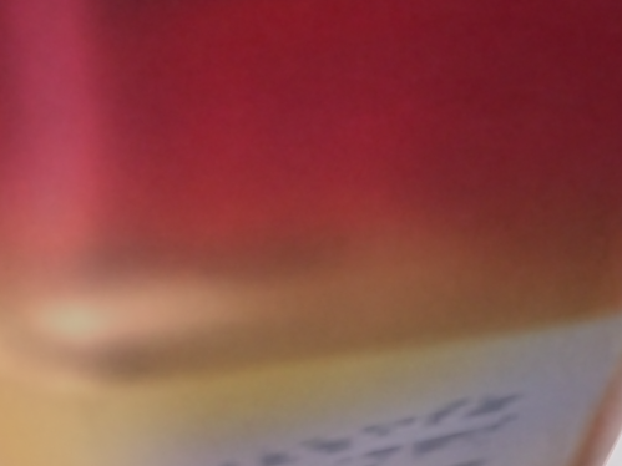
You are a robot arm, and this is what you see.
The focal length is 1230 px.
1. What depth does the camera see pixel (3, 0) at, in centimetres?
about 6.1 cm
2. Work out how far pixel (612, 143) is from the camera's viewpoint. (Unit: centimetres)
about 7.7 cm
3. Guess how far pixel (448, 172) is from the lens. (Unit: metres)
about 0.077 m
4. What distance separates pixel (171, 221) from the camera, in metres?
about 0.077 m
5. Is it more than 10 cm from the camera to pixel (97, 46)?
nope
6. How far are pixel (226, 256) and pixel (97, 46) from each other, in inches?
about 0.8 in
